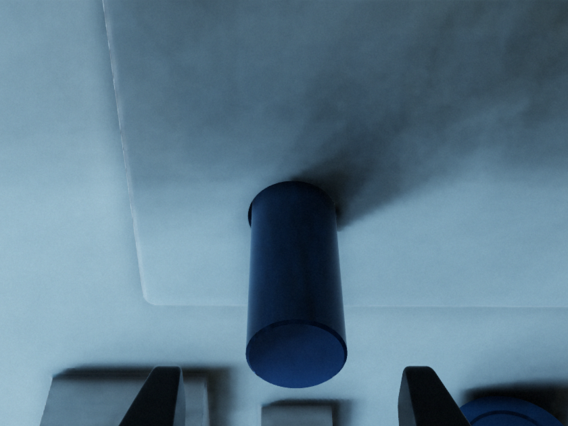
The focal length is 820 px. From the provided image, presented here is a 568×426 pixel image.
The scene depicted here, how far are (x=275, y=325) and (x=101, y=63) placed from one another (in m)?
0.062

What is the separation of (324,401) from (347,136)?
0.092m

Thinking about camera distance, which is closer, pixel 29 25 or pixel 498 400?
pixel 29 25

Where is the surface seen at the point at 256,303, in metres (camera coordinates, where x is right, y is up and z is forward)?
(-0.004, -0.014, 0.132)

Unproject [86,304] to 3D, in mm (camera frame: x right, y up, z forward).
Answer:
(-46, -21, 191)

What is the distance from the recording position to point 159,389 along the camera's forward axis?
0.378ft

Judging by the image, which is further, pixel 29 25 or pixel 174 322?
pixel 174 322

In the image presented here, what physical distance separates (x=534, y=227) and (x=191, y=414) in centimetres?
9.2

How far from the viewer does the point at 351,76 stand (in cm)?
13.8

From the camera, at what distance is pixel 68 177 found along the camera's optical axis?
16.8 centimetres

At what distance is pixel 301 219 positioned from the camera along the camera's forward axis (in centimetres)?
14.4

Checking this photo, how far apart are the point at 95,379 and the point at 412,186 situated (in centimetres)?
10.0

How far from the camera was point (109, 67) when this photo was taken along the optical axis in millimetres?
153

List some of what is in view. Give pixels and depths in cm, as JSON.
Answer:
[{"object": "blue peg", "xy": [297, 356], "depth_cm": 12.9}]

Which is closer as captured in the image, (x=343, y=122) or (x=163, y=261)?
(x=343, y=122)

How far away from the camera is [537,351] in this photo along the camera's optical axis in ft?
0.661

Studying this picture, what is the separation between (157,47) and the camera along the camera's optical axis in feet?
0.443

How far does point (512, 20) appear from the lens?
0.132 m
